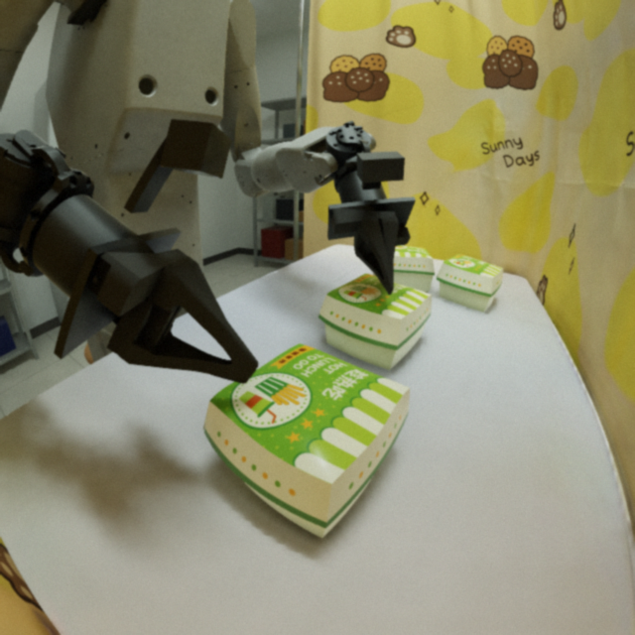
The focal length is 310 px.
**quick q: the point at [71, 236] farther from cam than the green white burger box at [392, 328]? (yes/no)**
No.

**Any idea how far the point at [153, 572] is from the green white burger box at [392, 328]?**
The green white burger box at [392, 328] lies at a distance from the point at [153, 572] of about 30.9 centimeters.

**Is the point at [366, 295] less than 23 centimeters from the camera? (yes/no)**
No.

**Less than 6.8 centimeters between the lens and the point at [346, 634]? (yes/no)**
No.

